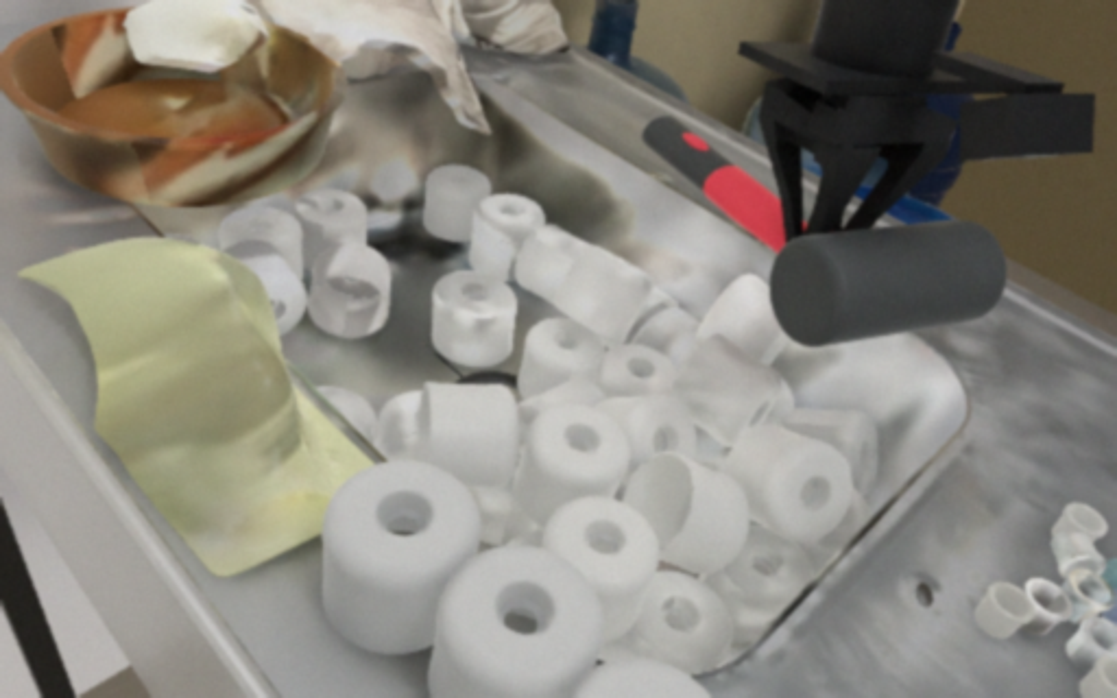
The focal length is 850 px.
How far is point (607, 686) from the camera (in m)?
0.268
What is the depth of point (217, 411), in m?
0.348
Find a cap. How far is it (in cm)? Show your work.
Location: (533, 590)
Edge pixels: (436, 621), (604, 621)
Span in the image = 604 - 436 = 168 px
Real span ≈ 5.7 cm
Depth = focal length × real span / span in the image = 850 × 5.7 / 168 = 28.8 cm
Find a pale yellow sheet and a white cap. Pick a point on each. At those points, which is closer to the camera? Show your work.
Pale yellow sheet: at (169, 347), depth ≈ 36.1 cm
White cap: at (786, 483), depth ≈ 45.3 cm
Depths: 36.1 < 45.3
Closer to the camera: pale yellow sheet
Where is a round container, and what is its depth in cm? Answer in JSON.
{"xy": [278, 97], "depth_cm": 62.3}
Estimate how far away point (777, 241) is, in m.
0.448
